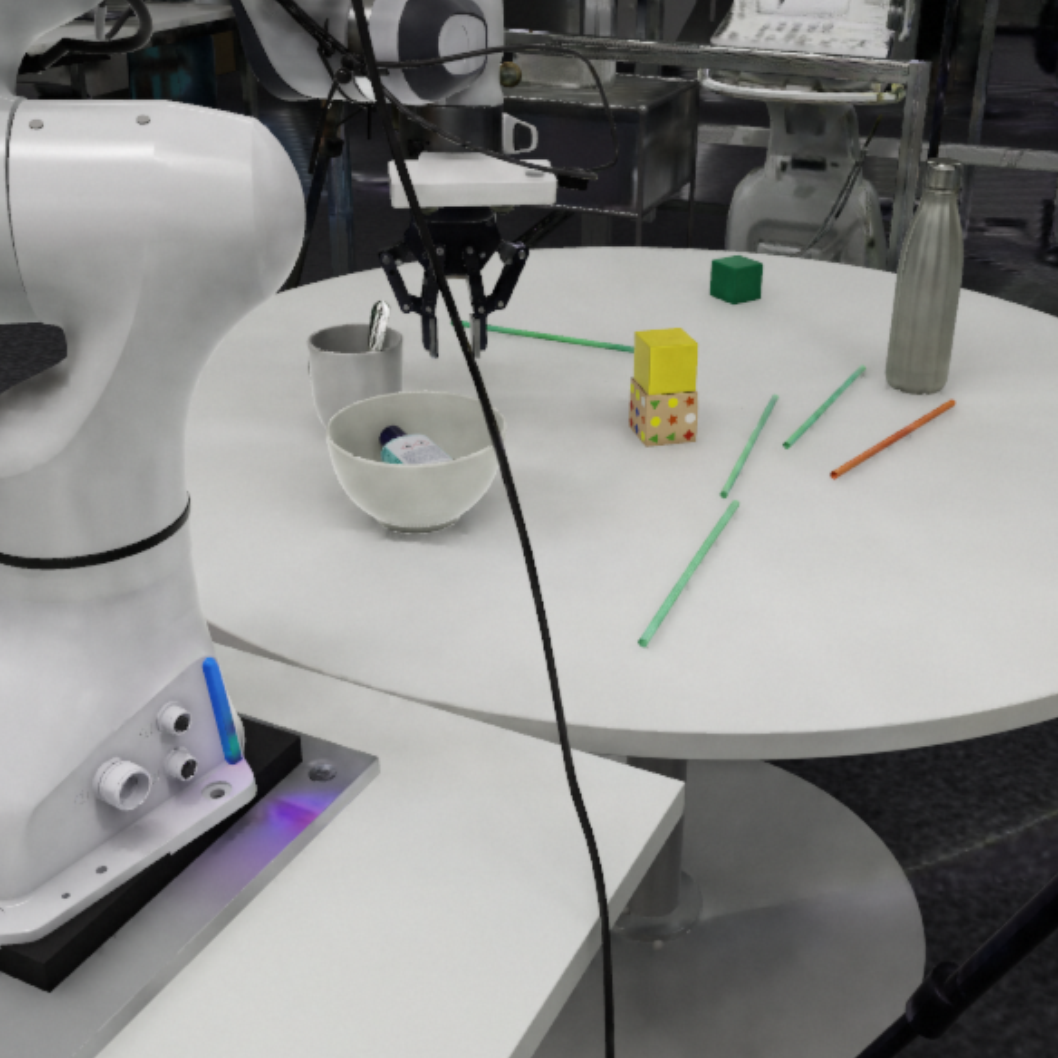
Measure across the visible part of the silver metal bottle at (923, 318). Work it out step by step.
Real span ≈ 21.7 cm
Opposite edges: (914, 394), (939, 194)
Span in the image = √((939 - 914)² + (394 - 194)²) = 202 px
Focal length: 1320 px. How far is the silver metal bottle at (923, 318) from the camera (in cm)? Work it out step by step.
Distance = focal length · real span / span in the image = 1320 · 21.7 / 202 = 141.8 cm
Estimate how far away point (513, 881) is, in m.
0.75
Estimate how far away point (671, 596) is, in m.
1.02
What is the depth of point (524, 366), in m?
1.49
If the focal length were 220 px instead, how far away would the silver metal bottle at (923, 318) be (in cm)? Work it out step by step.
Distance = focal length · real span / span in the image = 220 · 21.7 / 202 = 23.6 cm
